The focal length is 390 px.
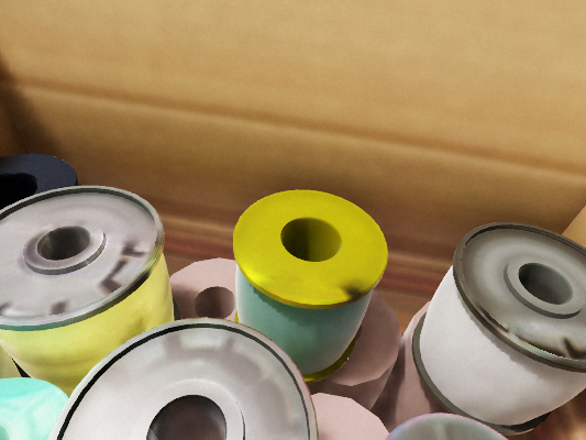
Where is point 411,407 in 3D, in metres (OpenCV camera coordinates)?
(0.062, 0.097, 0.200)

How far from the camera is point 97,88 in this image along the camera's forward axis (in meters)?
0.169

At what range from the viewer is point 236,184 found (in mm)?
196

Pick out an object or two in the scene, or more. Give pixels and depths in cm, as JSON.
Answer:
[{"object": "thread spool", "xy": [499, 307], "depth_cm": 13.5}]

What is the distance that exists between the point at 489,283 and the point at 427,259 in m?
0.073

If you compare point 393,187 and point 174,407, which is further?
point 393,187

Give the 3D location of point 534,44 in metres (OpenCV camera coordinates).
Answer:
(0.083, -0.060, 0.131)

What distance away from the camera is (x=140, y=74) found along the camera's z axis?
0.532 ft

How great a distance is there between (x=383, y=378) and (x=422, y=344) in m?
0.027

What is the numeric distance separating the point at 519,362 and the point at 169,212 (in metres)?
0.181

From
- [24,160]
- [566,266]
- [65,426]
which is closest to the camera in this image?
[65,426]

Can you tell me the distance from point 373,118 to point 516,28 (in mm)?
56

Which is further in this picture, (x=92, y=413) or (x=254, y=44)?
(x=254, y=44)

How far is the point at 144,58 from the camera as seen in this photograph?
15.7 cm

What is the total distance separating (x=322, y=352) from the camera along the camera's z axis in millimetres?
156

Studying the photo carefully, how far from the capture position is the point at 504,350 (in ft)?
0.431

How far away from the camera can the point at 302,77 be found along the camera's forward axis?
0.501 feet

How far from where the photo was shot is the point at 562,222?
177mm
